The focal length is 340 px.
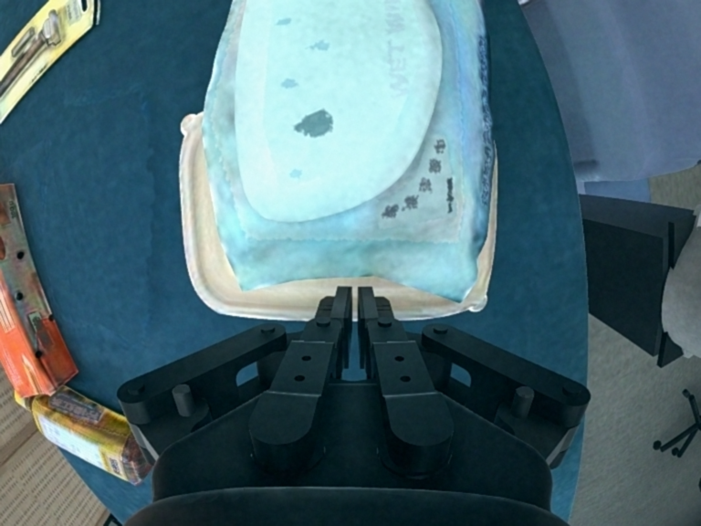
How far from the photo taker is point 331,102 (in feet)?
0.357

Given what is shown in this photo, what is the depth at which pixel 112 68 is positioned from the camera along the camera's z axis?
21.3 centimetres

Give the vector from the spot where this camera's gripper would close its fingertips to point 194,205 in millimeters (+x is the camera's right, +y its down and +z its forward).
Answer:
(-95, -56, 35)

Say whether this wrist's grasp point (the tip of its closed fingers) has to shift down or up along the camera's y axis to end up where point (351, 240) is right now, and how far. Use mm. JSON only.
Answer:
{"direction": "up", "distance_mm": 31}

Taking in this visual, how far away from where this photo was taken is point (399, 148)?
112mm

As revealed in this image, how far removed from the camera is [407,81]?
107 millimetres

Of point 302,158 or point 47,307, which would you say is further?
point 47,307

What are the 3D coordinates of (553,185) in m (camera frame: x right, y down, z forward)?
(0.161, -0.061, 0.232)

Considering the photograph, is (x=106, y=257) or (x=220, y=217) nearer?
(x=220, y=217)

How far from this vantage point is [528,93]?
215 millimetres

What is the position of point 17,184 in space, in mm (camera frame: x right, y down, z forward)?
(-361, -86, 236)

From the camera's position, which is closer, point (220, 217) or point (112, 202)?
point (220, 217)

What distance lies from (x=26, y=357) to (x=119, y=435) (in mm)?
130

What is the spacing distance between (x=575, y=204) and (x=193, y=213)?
0.930 ft

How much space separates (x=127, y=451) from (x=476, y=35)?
410 millimetres

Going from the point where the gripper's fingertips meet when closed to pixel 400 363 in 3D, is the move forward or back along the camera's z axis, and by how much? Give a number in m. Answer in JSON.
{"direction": "back", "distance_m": 0.072}

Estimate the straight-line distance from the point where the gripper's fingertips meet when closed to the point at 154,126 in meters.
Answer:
0.219

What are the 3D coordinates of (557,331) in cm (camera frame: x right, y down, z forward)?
(18.4, 6.0, 26.1)

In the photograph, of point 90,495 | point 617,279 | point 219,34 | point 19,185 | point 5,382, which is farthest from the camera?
point 90,495

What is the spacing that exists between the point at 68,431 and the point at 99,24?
0.405m

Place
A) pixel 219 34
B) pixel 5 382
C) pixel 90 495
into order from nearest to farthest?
1. pixel 219 34
2. pixel 5 382
3. pixel 90 495

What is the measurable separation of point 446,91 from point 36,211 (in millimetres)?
384

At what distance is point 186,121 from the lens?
0.177 m

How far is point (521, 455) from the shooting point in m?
0.055

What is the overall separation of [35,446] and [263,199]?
1221mm

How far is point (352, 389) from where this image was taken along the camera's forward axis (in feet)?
0.266

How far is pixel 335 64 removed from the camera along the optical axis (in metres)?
0.106
